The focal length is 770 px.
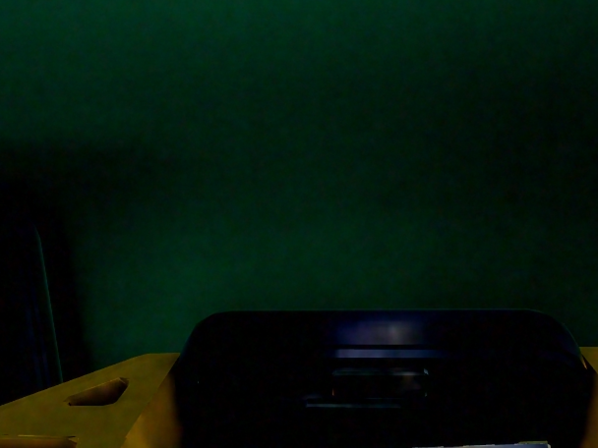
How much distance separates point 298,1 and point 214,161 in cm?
2.6

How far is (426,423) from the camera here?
0.292 ft

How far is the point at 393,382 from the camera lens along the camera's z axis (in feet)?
0.277

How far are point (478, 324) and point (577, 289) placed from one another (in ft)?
0.143

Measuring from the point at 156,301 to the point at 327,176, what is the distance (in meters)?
0.034

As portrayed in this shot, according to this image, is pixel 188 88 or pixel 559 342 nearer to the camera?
pixel 559 342

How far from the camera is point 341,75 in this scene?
0.109 meters

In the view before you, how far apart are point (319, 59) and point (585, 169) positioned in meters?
0.043

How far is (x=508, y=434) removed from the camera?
9.0 cm

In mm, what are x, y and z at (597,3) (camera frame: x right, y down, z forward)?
(41, -30, 104)

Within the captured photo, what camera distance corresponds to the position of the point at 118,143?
0.114 m

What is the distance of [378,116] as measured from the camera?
11.1cm

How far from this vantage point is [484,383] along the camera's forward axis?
85 mm

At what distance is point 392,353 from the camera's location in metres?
0.083

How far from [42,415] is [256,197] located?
0.159 ft

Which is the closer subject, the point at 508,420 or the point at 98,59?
the point at 508,420

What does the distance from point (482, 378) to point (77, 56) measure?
7.0 centimetres

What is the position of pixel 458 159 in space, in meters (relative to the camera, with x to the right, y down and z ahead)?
(0.024, -0.010, 0.113)

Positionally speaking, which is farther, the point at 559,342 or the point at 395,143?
the point at 395,143

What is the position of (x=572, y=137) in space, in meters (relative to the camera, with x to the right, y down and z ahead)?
(0.040, -0.013, 0.112)

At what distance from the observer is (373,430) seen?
0.297 feet
